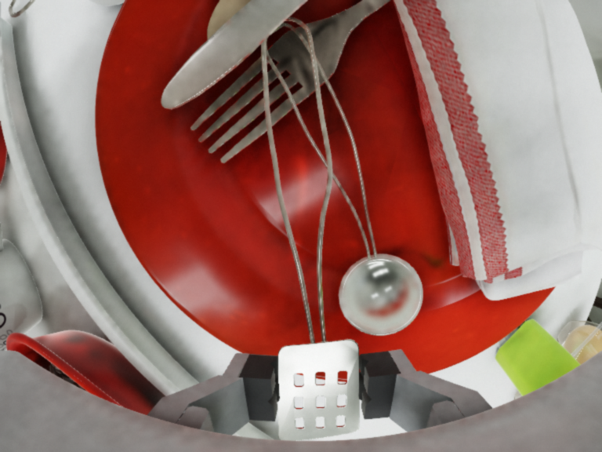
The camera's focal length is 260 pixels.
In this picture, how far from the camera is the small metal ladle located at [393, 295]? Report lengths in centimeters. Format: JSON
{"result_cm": 10.7}
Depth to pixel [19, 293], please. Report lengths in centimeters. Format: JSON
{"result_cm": 10.6}
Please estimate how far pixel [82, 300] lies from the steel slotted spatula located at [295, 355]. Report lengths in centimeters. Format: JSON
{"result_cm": 10.9}
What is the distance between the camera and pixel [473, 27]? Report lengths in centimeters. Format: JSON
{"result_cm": 5.4}
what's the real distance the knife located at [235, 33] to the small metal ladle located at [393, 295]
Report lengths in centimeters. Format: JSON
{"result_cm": 11.6}
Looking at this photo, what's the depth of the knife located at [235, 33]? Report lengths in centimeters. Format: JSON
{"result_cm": 6.1}
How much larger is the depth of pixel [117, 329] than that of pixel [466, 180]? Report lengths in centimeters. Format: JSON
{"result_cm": 2.0}
